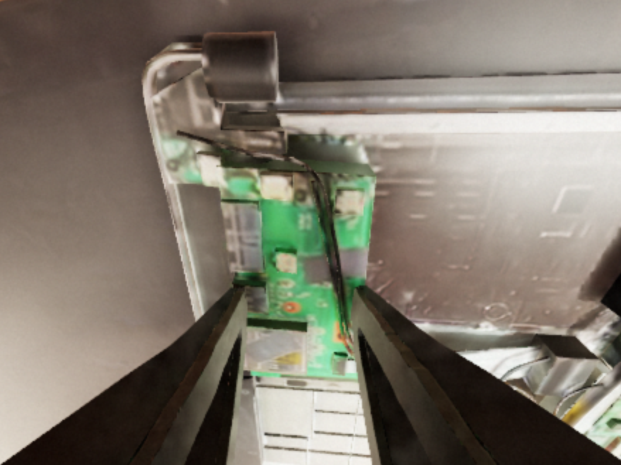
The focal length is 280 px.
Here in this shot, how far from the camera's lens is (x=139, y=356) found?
0.15 m

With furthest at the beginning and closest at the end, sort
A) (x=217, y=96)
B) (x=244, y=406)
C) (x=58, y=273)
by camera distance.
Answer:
(x=244, y=406) > (x=58, y=273) > (x=217, y=96)

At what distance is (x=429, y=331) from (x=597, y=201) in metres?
0.07

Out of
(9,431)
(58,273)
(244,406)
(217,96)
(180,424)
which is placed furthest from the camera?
(9,431)

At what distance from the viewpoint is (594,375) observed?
0.412 ft

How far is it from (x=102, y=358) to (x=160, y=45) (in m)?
0.17

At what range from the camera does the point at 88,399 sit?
171 mm

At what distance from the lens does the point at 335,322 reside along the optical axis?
4.19 inches

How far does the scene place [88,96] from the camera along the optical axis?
0.08 meters

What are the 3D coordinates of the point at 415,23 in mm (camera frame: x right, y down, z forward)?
(28, -60, 79)

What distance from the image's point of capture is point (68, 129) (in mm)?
89

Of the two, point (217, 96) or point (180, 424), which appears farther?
point (217, 96)

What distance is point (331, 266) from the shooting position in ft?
0.29

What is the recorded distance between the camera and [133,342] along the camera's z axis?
14.4cm

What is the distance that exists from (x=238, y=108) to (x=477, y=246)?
3.70 inches

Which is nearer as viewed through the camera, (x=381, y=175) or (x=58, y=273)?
(x=381, y=175)

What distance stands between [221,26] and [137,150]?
5.2 centimetres

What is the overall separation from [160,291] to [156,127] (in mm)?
84

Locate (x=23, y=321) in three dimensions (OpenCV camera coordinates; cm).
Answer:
(-16.1, 4.8, 13.7)

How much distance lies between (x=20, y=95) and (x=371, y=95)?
0.12 metres

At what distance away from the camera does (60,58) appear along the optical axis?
0.257ft

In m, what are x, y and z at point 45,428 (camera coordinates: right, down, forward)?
(-0.201, 0.146, 0.191)

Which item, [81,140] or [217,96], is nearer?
[217,96]
